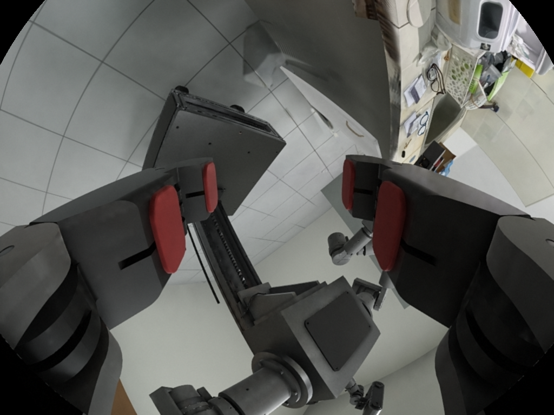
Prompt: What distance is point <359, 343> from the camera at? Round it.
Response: 46 cm

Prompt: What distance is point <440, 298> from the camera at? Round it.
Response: 5 cm

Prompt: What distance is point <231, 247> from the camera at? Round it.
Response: 85 cm

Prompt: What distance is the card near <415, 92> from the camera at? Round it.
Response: 36 cm

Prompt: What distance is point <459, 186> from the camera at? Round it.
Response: 6 cm

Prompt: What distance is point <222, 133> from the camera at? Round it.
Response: 71 cm

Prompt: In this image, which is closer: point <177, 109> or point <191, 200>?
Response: point <191, 200>

